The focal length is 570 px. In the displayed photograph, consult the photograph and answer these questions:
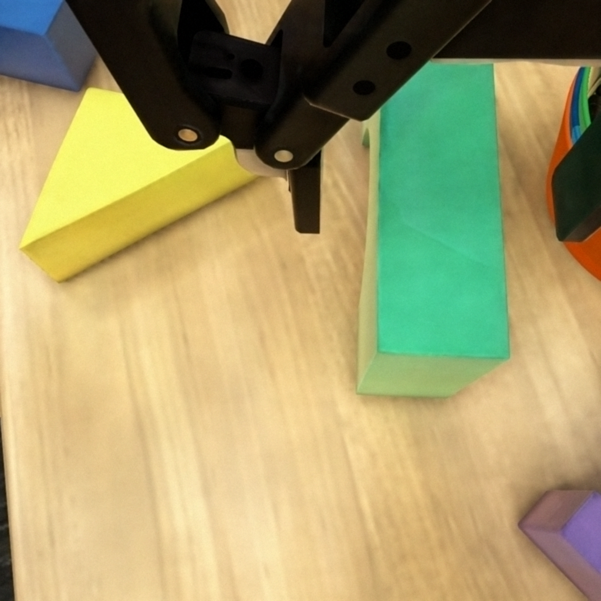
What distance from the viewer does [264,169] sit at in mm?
130

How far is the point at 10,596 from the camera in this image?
1111mm

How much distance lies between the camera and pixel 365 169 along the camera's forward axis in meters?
0.260

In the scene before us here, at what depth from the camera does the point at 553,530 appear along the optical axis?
0.593ft

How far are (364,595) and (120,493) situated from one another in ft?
0.322

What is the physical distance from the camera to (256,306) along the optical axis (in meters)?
0.241

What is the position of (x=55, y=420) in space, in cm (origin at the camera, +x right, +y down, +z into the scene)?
(-9.8, 4.8, 22.8)

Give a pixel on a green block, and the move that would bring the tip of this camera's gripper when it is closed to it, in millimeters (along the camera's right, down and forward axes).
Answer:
[448,344], offset (2, 37, -8)

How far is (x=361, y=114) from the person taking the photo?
0.094 metres

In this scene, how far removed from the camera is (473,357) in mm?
157

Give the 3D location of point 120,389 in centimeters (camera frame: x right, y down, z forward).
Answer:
(-7.3, 3.6, 23.1)

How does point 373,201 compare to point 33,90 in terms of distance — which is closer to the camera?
point 373,201

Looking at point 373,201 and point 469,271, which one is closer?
point 469,271

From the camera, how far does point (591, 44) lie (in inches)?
3.41

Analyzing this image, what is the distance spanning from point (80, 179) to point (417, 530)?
0.183 m

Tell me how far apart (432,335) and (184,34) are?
0.097 metres

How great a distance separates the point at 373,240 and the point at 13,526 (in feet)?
0.562

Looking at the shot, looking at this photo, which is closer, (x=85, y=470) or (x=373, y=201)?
(x=373, y=201)
